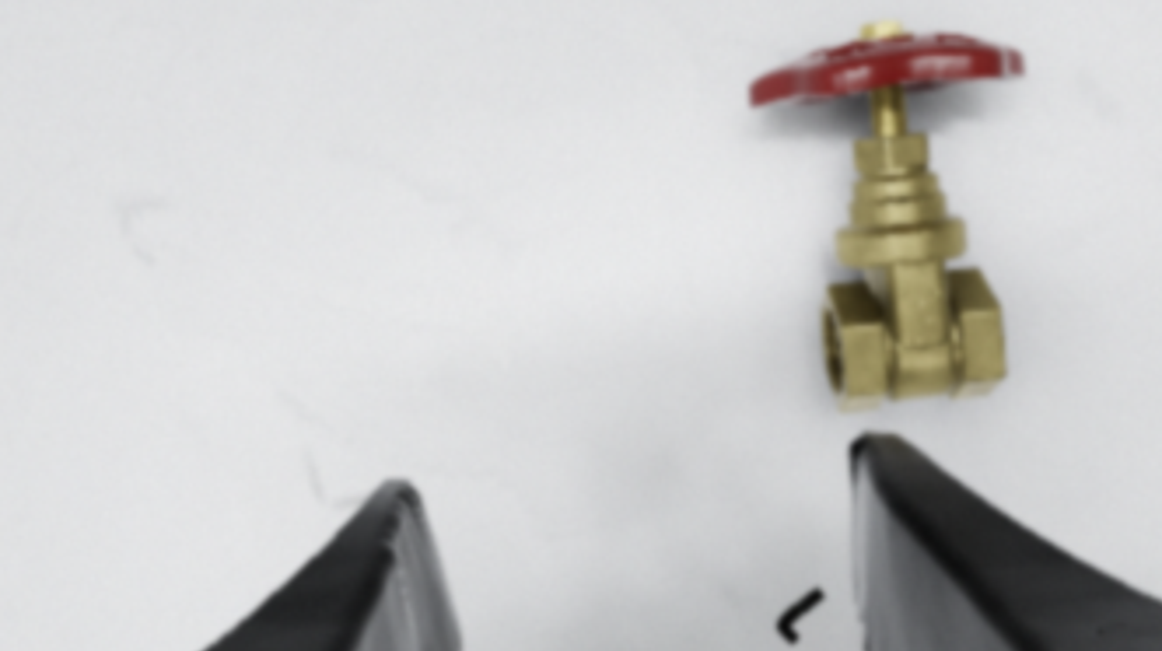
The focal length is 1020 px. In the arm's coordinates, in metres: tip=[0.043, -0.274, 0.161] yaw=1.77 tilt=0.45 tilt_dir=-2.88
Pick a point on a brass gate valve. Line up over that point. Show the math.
Brass gate valve: pixel (897, 246)
Where the gripper would land: (657, 469)
Offset right in the picture ≈ 0.047 m
Offset up in the picture ≈ 0.040 m
Picture right, in the arm's axes = (cos(yaw), sin(yaw)) = (cos(1.77), sin(1.77)) = (-0.198, 0.980)
Picture up, in the arm's axes = (-sin(yaw), cos(yaw)) = (-0.980, -0.198)
Move = offset right × picture right + offset up × picture up = 0.047 × (-0.198, 0.980) + 0.040 × (-0.980, -0.198) = (-0.049, 0.038) m
Target = tip + move = (0.043, -0.274) + (-0.049, 0.038) = (-0.006, -0.236) m
Distance to move = √((-0.049)² + 0.038²) = 0.062 m
Lined up already (within 0.02 m)? 0.062 ≥ 0.02, so no
